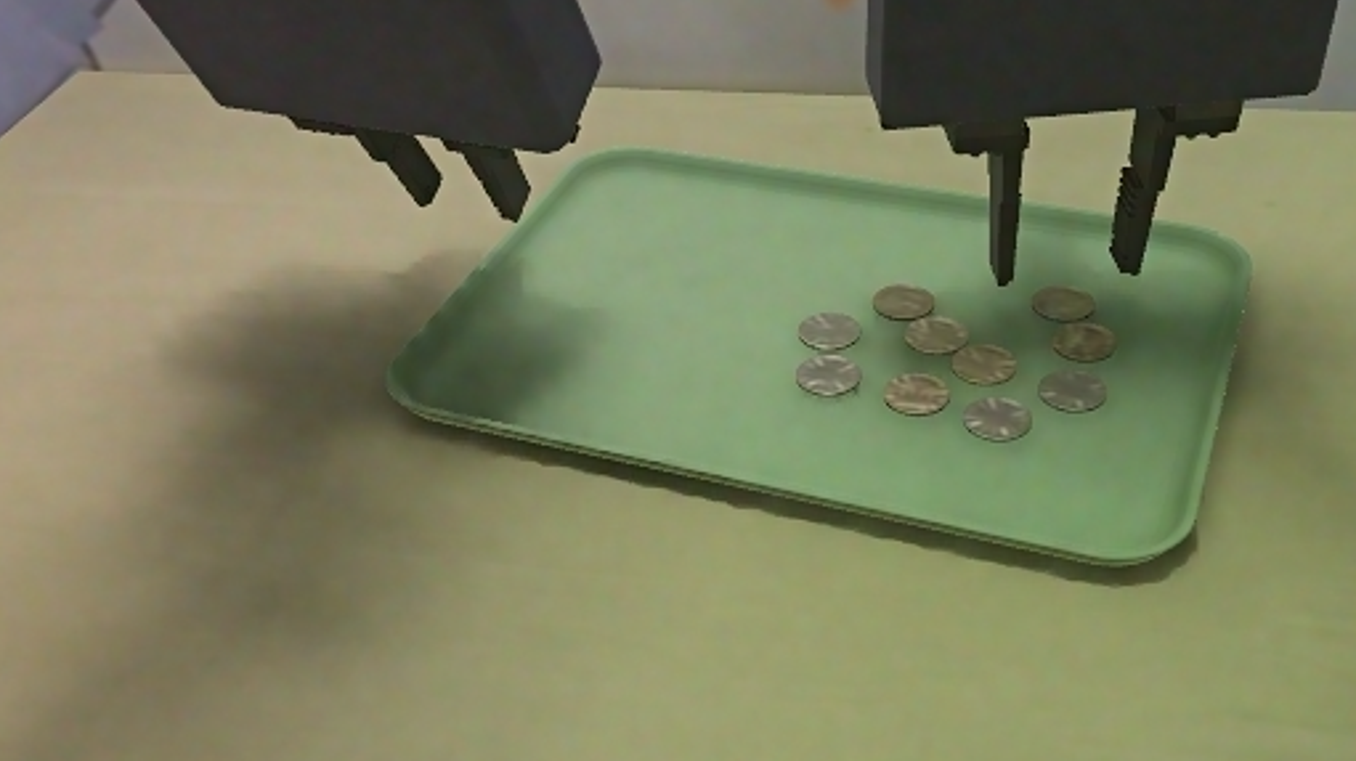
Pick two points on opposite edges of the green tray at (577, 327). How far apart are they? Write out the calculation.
Actual size ~ 29.7 cm
Opposite edges: (488, 252), (1220, 411)
Size in the image = sqrt((1220 - 488)**2 + (411 - 252)**2) = 749 px
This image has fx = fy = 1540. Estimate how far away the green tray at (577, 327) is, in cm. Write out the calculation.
Depth = focal length * actual size / size in the image = 1540 * 29.7 / 749 = 61.1 cm
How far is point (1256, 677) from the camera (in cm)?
44.6
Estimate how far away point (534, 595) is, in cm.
49.2
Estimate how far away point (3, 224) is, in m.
0.702
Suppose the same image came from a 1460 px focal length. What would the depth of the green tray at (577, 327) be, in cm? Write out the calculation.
Depth = focal length * actual size / size in the image = 1460 * 29.7 / 749 = 57.9 cm
